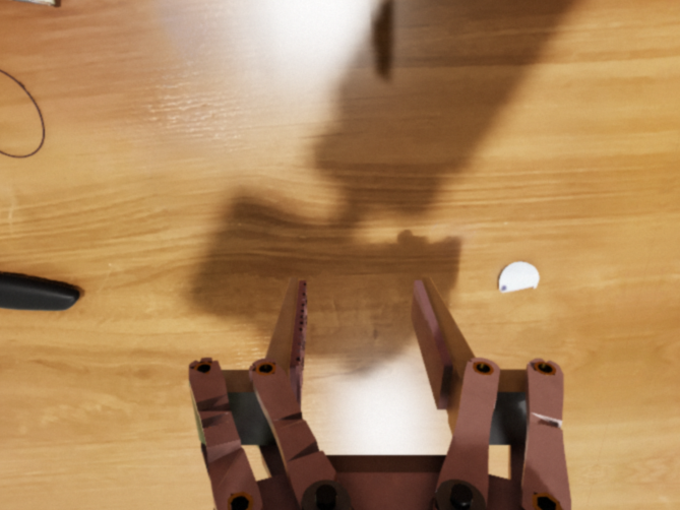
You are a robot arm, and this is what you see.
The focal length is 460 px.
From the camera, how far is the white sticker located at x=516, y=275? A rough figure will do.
~28 centimetres
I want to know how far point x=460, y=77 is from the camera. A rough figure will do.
~23 centimetres
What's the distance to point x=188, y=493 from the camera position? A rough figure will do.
~37 centimetres
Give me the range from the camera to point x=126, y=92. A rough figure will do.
~23 centimetres
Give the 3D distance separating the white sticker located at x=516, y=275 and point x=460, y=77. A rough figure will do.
~12 centimetres
